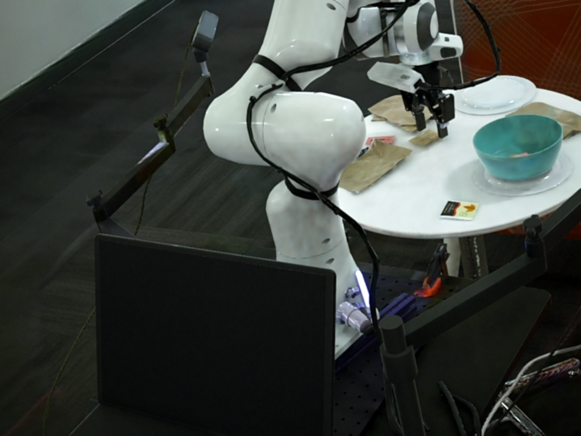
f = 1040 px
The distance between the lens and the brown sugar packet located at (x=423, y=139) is 2.2 m.
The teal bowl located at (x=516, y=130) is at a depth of 2.1 m.
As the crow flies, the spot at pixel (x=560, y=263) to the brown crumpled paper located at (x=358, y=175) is 1.1 m.
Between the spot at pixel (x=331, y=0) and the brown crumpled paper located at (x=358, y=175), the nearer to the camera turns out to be the spot at pixel (x=331, y=0).
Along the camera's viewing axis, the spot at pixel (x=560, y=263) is 3.0 m out.
